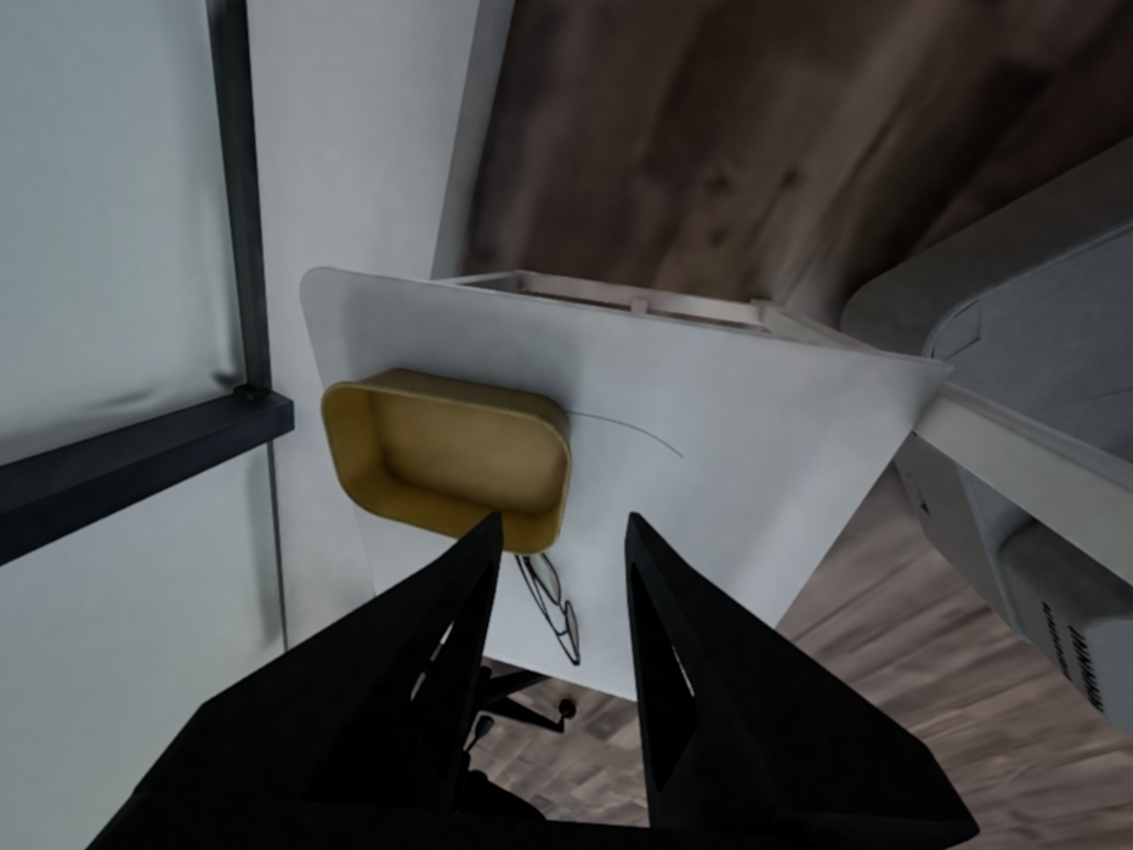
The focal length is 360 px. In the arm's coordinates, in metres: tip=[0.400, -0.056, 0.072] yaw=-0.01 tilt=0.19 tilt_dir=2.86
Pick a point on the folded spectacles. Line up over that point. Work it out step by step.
Folded spectacles: at (539, 567)
Where the gripper would land: (613, 388)
Error right in the image ~ -0.043 m
Error up in the image ~ -0.153 m
Image right, in the arm's axes = (cos(yaw), sin(yaw)) = (cos(-0.01), sin(-0.01)) = (1.000, -0.010)
Image up, in the arm's axes = (-sin(yaw), cos(yaw)) = (0.010, 1.000)
Move = error right * image right + error up * image up = -0.043 * (1.000, -0.010) + (-0.153) * (0.010, 1.000) = (-0.045, -0.153) m
New position = tip + move = (0.400, -0.056) + (-0.045, -0.153) = (0.355, -0.209) m
Length of the move = sqrt((-0.045)**2 + (-0.153)**2) = 0.159 m
Already lined up (within 0.02 m)? 0.159 >= 0.02, so no
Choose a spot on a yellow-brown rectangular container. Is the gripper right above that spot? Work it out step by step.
Yellow-brown rectangular container: at (445, 451)
Where the gripper would land: (613, 388)
Error right in the image ~ -0.124 m
Error up in the image ~ -0.061 m
Image right, in the arm's axes = (cos(yaw), sin(yaw)) = (cos(-0.01), sin(-0.01)) = (1.000, -0.010)
Image up, in the arm's axes = (-sin(yaw), cos(yaw)) = (0.010, 1.000)
Move = error right * image right + error up * image up = -0.124 * (1.000, -0.010) + (-0.061) * (0.010, 1.000) = (-0.125, -0.060) m
New position = tip + move = (0.400, -0.056) + (-0.125, -0.060) = (0.275, -0.116) m
Length of the move = sqrt((-0.125)**2 + (-0.060)**2) = 0.139 m
Lined up (within 0.02 m)? 0.139 >= 0.02, so no
